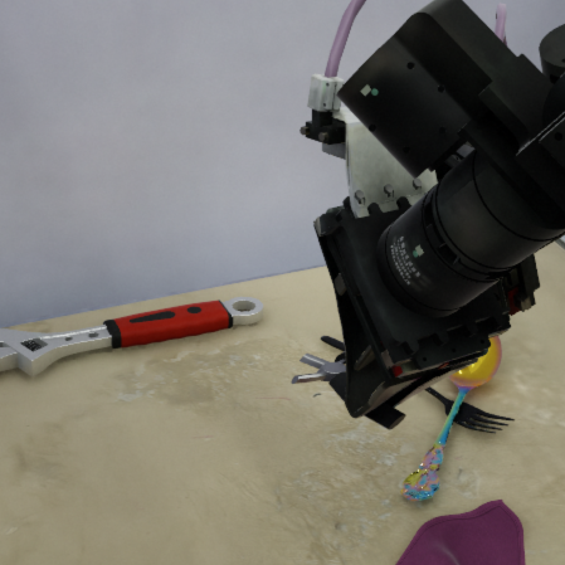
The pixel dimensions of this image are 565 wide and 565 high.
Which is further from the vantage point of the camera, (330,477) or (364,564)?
(330,477)

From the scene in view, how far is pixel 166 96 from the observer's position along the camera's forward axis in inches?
42.95

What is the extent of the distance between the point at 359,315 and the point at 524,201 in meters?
0.130

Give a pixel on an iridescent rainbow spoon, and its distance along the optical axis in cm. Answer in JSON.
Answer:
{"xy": [414, 491], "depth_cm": 85.1}

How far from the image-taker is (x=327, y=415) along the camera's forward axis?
0.943m

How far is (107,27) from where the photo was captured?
1047 millimetres

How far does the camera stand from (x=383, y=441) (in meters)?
0.911

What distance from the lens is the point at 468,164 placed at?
57.4 cm

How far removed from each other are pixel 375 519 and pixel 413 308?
0.807 feet

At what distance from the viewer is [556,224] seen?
0.559 m

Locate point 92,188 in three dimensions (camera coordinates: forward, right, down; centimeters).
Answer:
(110.6, -17.1, -8.5)

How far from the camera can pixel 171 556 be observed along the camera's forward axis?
807 millimetres

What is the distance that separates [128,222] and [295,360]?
0.225 metres

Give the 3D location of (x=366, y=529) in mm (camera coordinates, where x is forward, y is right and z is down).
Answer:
(823, 56, 165)

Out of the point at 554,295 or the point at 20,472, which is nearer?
the point at 20,472

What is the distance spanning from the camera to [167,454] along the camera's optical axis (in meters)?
0.906

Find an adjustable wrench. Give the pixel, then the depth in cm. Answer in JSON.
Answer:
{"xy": [27, 347], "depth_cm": 102.7}

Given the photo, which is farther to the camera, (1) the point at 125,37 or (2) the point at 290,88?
(2) the point at 290,88

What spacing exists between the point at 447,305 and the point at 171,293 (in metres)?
0.564
